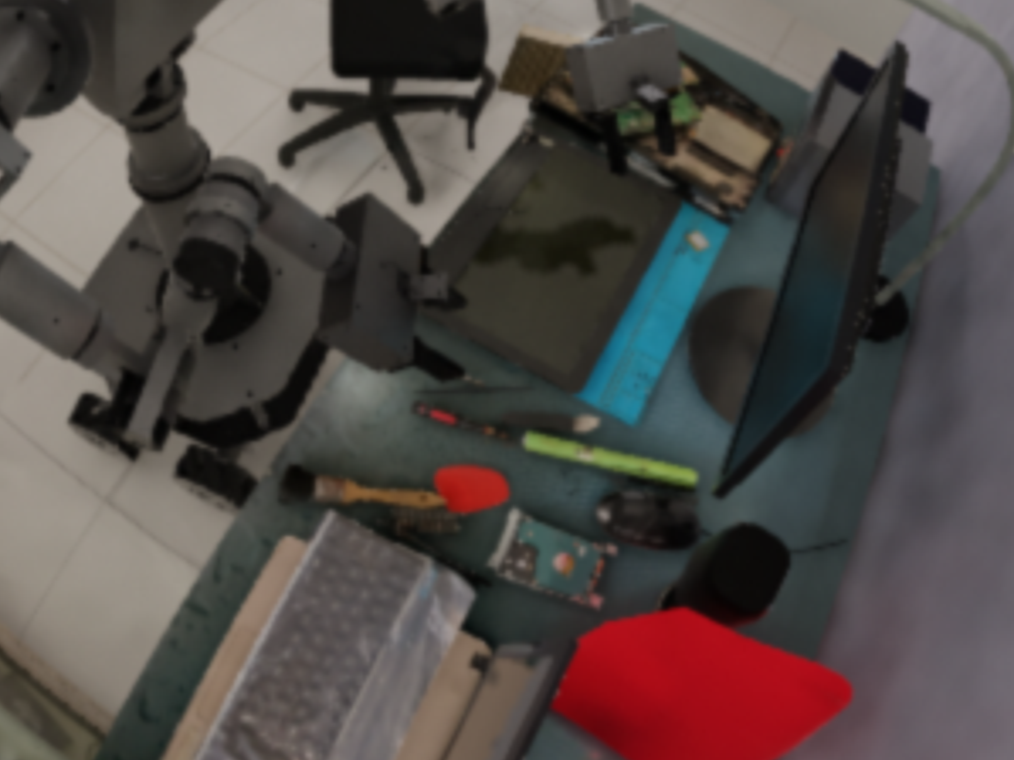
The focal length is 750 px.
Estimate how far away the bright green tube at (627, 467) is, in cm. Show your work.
Actual span ≈ 20.8 cm
Edge pixels: (522, 444), (694, 483)
Span in the image = √((694 - 522)² + (483 - 444)²) = 176 px
Depth = focal length × actual span / span in the image = 750 × 20.8 / 176 = 88.6 cm
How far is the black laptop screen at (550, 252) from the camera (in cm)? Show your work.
Actual span ≈ 18.1 cm
Edge pixels: (498, 223), (616, 290)
Span in the image = √((616 - 498)² + (290 - 223)²) = 136 px
Depth = focal length × actual span / span in the image = 750 × 18.1 / 136 = 99.8 cm
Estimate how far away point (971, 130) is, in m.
1.23
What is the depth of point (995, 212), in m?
0.96
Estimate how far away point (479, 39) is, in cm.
172.4
